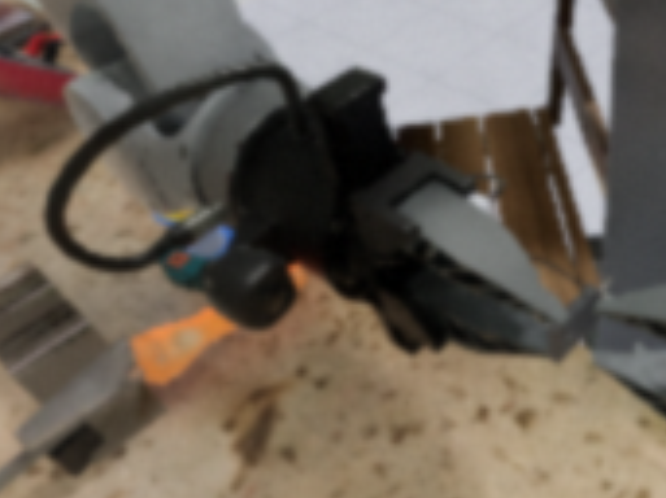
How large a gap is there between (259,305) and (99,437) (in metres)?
0.184

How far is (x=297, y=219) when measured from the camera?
0.992 ft

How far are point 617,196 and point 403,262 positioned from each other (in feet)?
1.088

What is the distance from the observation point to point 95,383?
40.8 cm

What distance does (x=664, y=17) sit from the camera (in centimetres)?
43.5

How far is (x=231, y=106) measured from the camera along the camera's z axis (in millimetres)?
344

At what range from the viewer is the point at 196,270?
0.314 meters

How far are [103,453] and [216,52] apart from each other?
22.5cm

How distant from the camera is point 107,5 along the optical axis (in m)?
0.364

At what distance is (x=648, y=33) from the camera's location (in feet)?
1.480

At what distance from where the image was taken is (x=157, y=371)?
1.391 ft

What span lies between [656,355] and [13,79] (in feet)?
1.906

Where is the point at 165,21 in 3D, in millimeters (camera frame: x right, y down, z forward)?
(-69, -102, 367)

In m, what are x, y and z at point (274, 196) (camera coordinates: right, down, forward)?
(-0.020, -0.020, 0.315)
